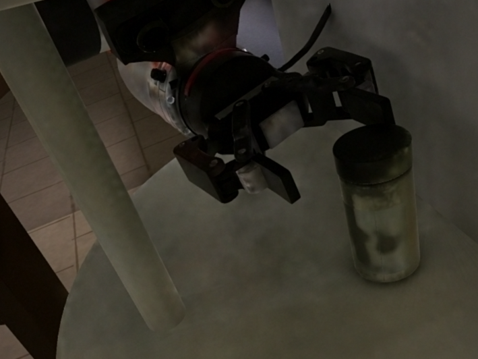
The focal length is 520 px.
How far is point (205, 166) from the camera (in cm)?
32.9
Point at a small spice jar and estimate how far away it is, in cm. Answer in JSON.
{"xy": [381, 230], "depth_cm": 31.0}
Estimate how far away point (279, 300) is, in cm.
35.4
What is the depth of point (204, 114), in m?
0.386
